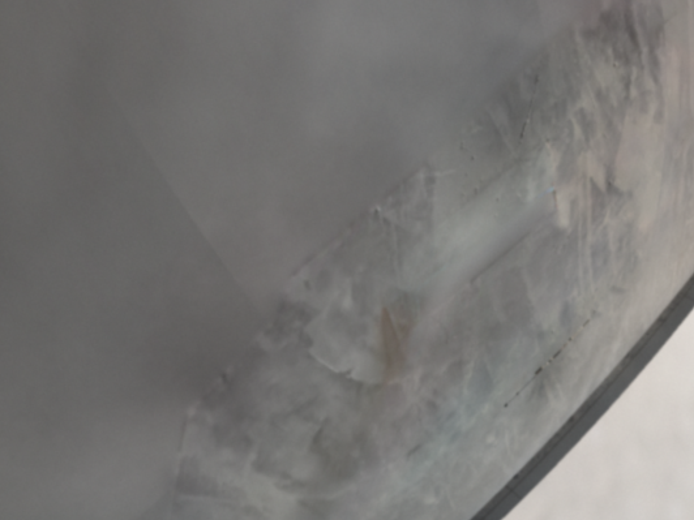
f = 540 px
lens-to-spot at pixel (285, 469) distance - 57.5 centimetres
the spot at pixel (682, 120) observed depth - 76.3 centimetres
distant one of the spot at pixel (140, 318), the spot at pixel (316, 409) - the spot at pixel (316, 409)
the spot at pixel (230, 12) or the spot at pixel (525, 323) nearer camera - the spot at pixel (230, 12)
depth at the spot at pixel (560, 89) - 56.6 centimetres
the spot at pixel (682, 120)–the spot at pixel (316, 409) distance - 74.2 centimetres
